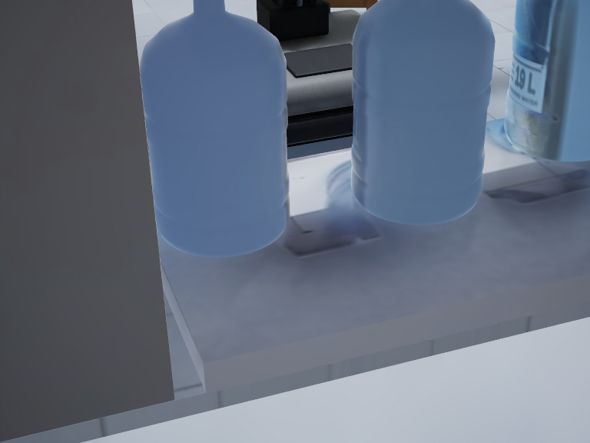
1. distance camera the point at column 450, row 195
1.90 m.
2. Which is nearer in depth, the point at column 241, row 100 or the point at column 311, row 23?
The point at column 241, row 100.
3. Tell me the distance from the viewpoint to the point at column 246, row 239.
1.82 m.
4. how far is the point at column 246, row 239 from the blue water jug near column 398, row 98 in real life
0.39 m.
